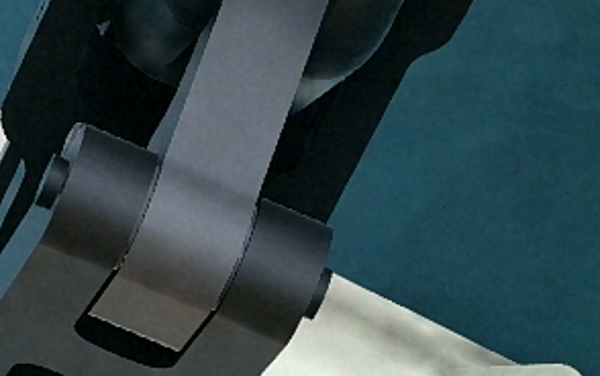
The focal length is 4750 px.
Depth to the point at <294, 9>, please. I need it in centimeters. 42.9
In this picture, how far from the camera is the point at <364, 101>, in centimeters? 46.0
I'm trying to figure out if the point at <9, 150> or the point at <450, 283> is closer to the camera. Which? point at <9, 150>
How far away does the point at <207, 15> sit from the point where this was shot, in centimeters? 42.9
Estimate how far from the lens the point at <452, 274> is. I need it in centimeters. 62.2
how far away is the point at <472, 370> from the camera in this shot
I need it in centimeters. 60.0
need distance the point at <294, 9> to the point at <450, 283>
I need it in centimeters. 19.5
